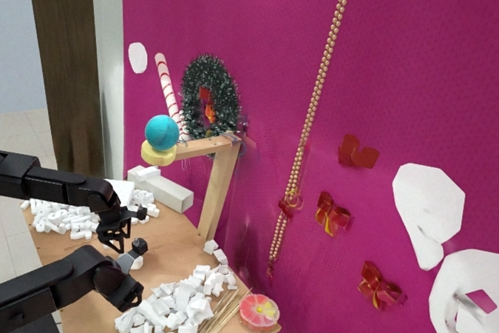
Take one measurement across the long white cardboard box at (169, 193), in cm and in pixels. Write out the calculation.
Actual size ≈ 28.0 cm
Edges: (127, 172), (192, 205)
Size in the image = √((192 − 127)² + (205 − 172)²) = 73 px
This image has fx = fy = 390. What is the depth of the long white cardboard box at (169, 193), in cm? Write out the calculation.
Depth = focal length × actual size ÷ size in the image = 390 × 28.0 ÷ 73 = 149.6 cm
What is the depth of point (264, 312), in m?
1.021
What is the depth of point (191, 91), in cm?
128.0
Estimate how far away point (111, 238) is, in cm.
102.7
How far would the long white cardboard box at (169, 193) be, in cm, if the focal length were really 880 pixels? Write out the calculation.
Depth = focal length × actual size ÷ size in the image = 880 × 28.0 ÷ 73 = 337.5 cm
